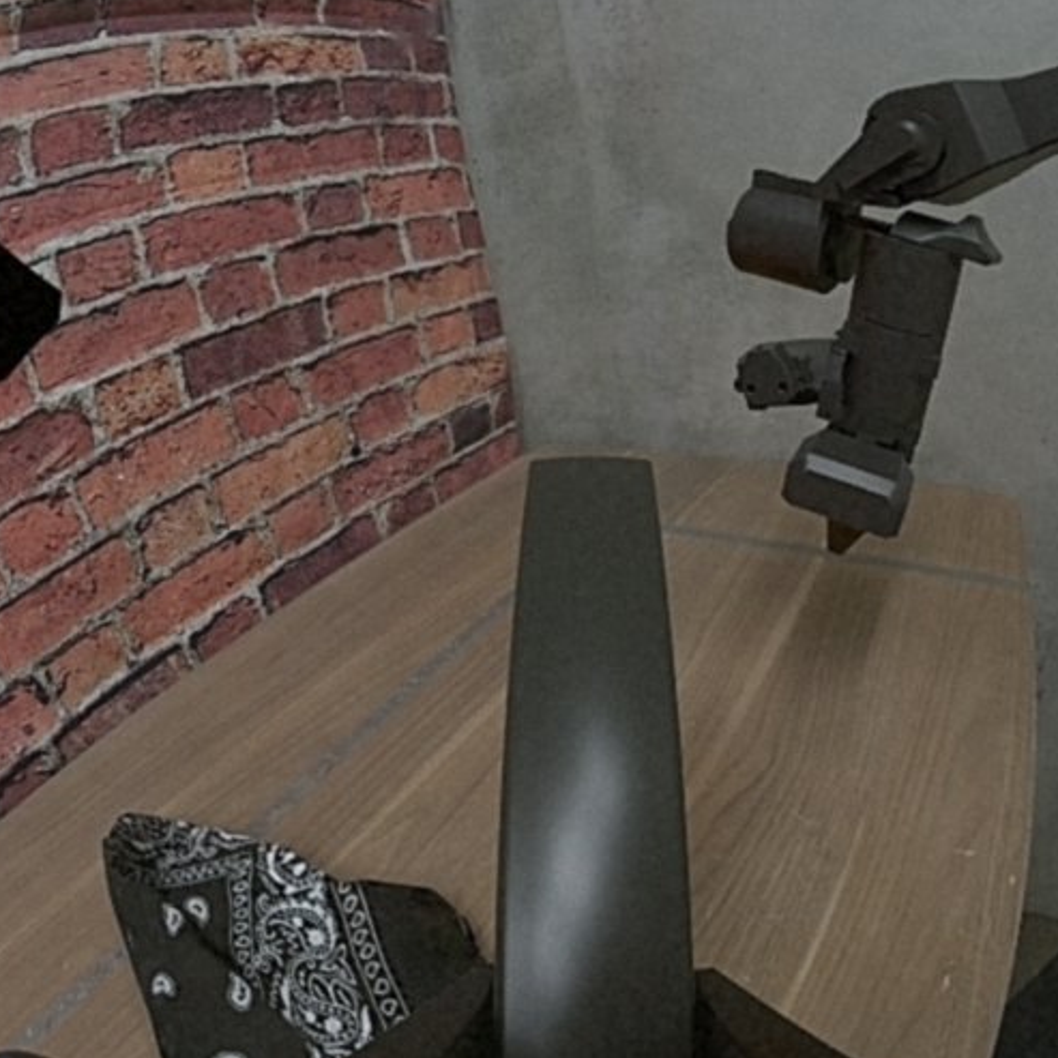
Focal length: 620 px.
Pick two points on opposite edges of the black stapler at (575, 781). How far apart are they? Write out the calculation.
Real size ≈ 3.0 cm
Edge pixels: (502, 781), (684, 781)
Apparent size = 684 − 502 = 182 px
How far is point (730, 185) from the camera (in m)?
0.66
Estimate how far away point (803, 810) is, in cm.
34.3
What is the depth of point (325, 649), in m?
0.57
